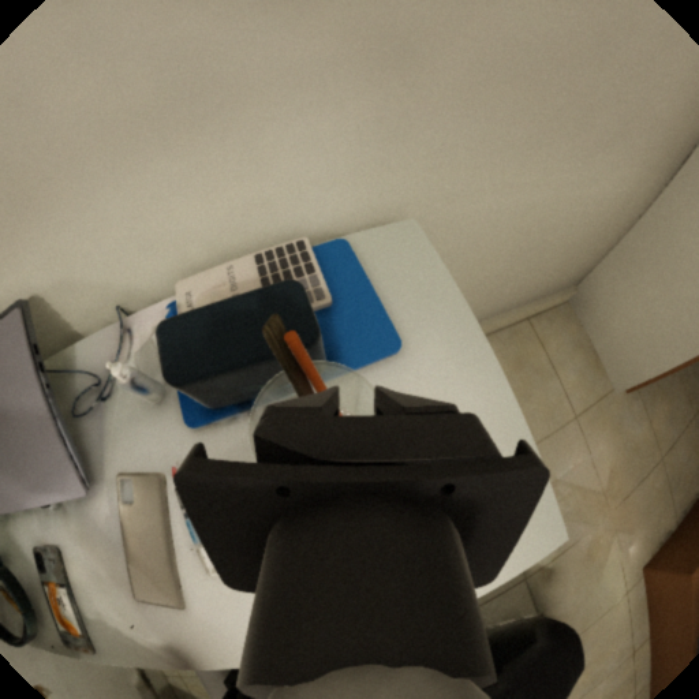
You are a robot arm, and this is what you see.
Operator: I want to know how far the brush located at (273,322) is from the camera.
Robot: Around 0.161 m.
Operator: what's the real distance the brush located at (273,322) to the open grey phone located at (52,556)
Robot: Around 0.448 m.
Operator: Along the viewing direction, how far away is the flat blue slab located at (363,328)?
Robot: Around 0.332 m.
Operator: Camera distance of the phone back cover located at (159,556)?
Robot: Around 0.242 m.
